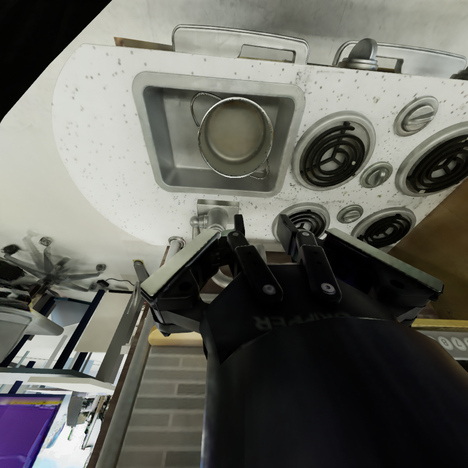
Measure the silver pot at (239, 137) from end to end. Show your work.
Real span ≈ 12.8 cm
Edge pixels: (198, 132), (273, 141)
Span in the image = √((273 - 198)² + (141 - 132)²) = 76 px
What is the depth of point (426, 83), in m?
0.250
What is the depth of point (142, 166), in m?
0.338
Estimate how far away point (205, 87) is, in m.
0.255
